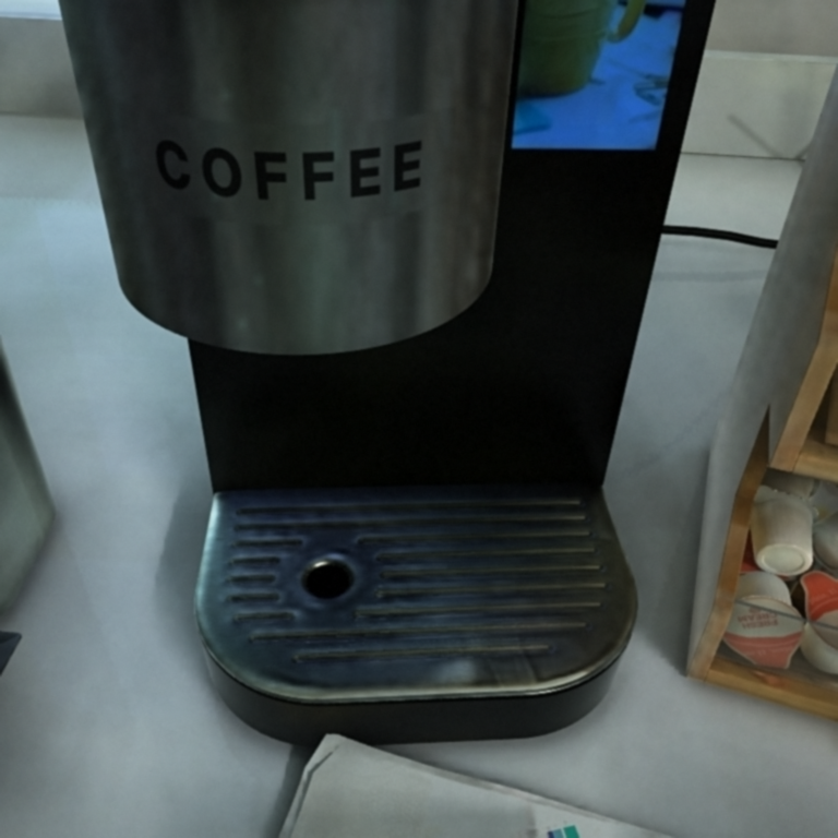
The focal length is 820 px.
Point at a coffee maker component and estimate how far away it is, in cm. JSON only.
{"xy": [266, 564], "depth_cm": 37.1}
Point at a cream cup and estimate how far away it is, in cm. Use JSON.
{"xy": [775, 516], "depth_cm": 37.6}
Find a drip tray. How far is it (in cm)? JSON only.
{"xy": [363, 716], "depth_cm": 32.8}
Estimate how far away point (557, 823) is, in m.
0.320
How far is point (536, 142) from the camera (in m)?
0.309
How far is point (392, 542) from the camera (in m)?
0.384
